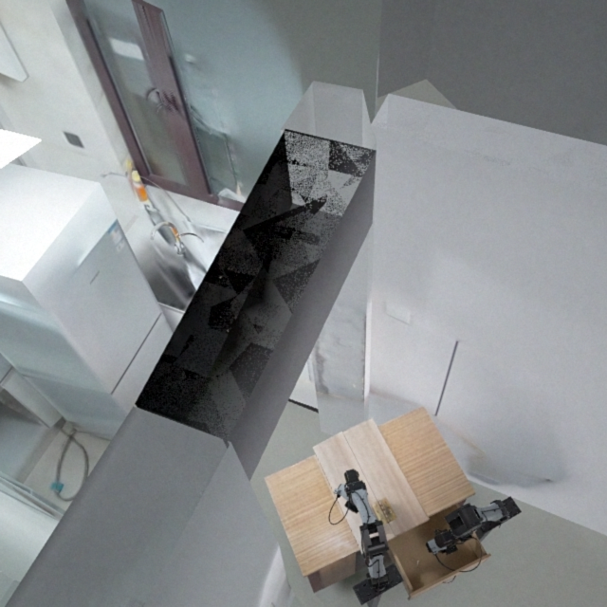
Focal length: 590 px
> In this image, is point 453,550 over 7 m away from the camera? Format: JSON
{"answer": false}
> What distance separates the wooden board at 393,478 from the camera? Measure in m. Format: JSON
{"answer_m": 2.79}
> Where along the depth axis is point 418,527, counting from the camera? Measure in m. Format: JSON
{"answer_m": 2.85}
